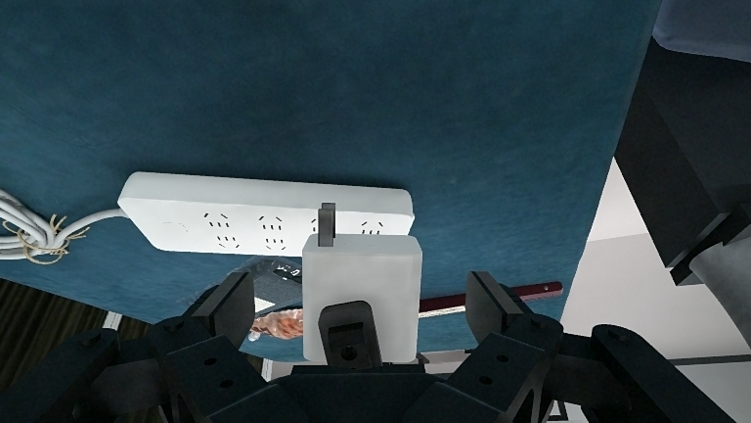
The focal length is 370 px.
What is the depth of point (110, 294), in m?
0.534
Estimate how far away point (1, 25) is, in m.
0.191
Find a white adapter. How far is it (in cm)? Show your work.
Position in the image: (369, 276)
Edges: (302, 281), (420, 283)
Size in pixels = sqrt((420 - 302)^2 + (283 - 281)^2) = 118 px
Physical size ≈ 4.9 cm
Depth = focal length * physical size / size in pixels = 370 * 4.9 / 118 = 15.4 cm
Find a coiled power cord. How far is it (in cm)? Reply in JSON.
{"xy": [40, 235], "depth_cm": 34.7}
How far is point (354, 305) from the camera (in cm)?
14.8
